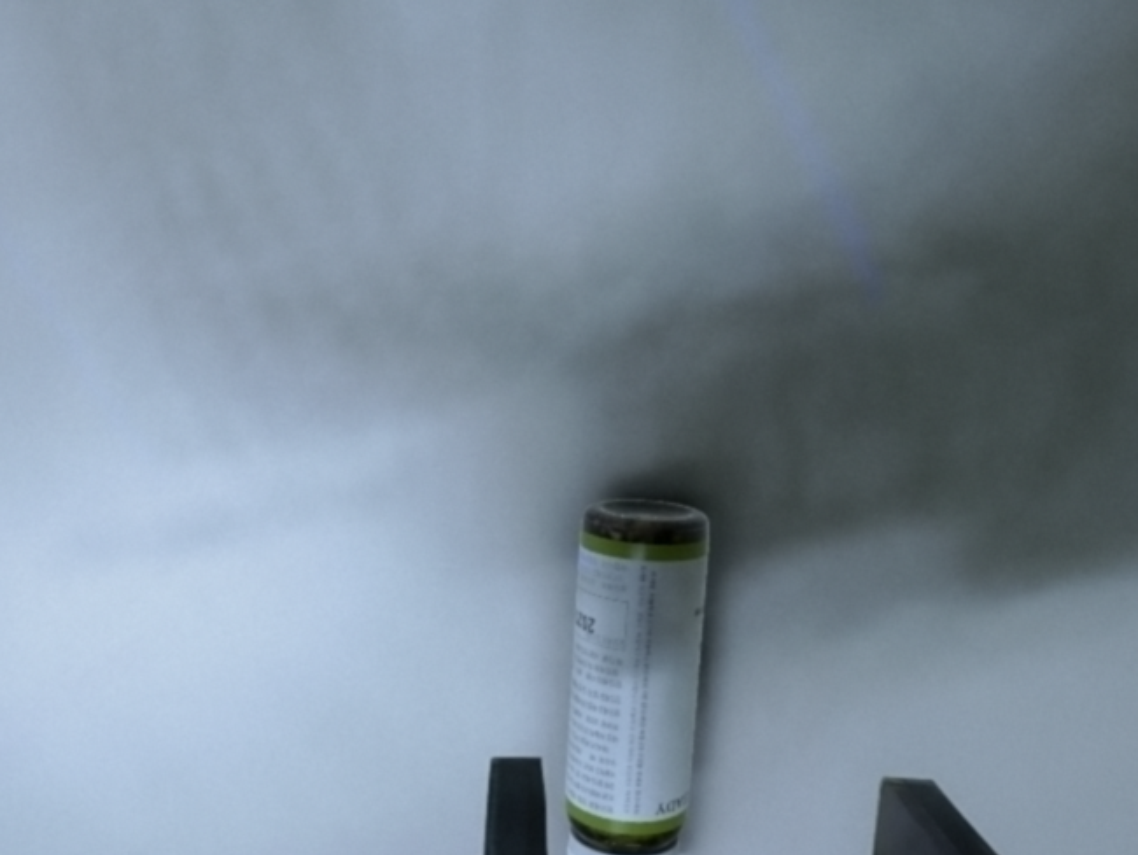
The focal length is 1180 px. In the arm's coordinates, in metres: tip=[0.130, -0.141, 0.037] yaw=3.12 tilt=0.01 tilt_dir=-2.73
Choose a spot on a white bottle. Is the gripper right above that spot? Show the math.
White bottle: pixel (643, 757)
Where the gripper would land: (656, 706)
Gap right in the image ≈ -0.002 m
Gap up in the image ≈ -0.010 m
Image right, in the arm's axes = (cos(yaw), sin(yaw)) = (cos(3.12), sin(3.12)) = (-1.000, 0.022)
Image up, in the arm's axes = (-sin(yaw), cos(yaw)) = (-0.022, -1.000)
Move = gap right × image right + gap up × image up = -0.002 × (-1.000, 0.022) + (-0.010) × (-0.022, -1.000) = (0.002, 0.010) m
Goal = tip + move = (0.130, -0.141) + (0.002, 0.010) = (0.132, -0.131) m
Distance to move = √(0.002² + 0.010²) = 0.010 m
Lined up (within 0.02 m)? 0.010 < 0.02, so yes
